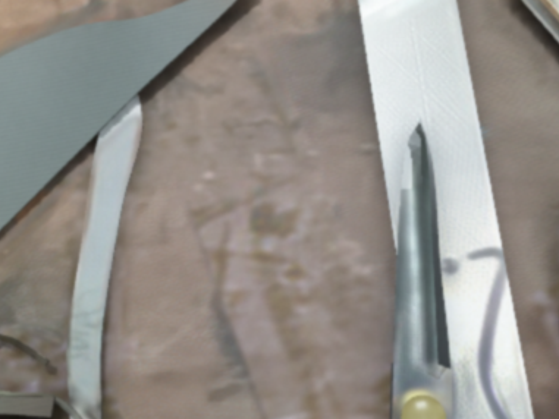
The thin white curved strip seen at [100, 207] has a depth from the camera of 29.2 centimeters.
Point [295, 104] has a depth from the camera of 29.7 centimeters.
The scissors seen at [415, 289] has a depth from the camera of 25.6 centimeters.
The large forked gray offcut seen at [5, 132] has a depth from the camera of 30.1 centimeters.
Point [445, 388] has a depth from the camera of 24.7 centimeters.
Point [470, 388] has a depth from the camera of 26.0 centimeters.
The distance between the lens and point [172, 107] is 30.1 centimeters.
